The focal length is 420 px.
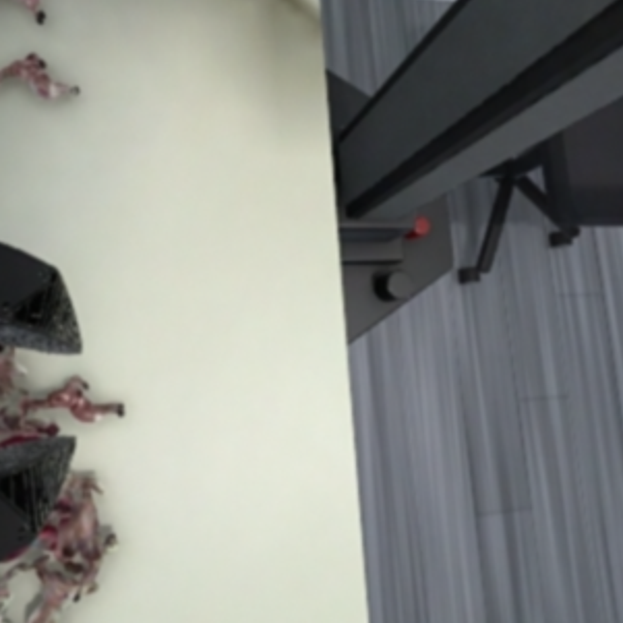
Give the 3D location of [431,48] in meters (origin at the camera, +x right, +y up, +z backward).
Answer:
(0.109, 0.290, -0.493)

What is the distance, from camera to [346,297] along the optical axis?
31.62 inches

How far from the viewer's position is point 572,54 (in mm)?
361

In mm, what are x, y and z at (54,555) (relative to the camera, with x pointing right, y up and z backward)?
(-140, -128, -195)

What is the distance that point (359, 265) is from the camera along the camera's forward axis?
82.0 cm

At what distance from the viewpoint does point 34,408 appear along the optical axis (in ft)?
0.632

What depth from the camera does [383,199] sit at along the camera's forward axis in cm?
62.2

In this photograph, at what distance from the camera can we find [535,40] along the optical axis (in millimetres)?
384

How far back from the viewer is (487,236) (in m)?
1.195

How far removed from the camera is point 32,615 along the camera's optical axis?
18.9 cm

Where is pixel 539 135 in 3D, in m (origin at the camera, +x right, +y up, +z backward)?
(0.201, 0.177, -0.475)

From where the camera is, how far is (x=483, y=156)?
508 millimetres
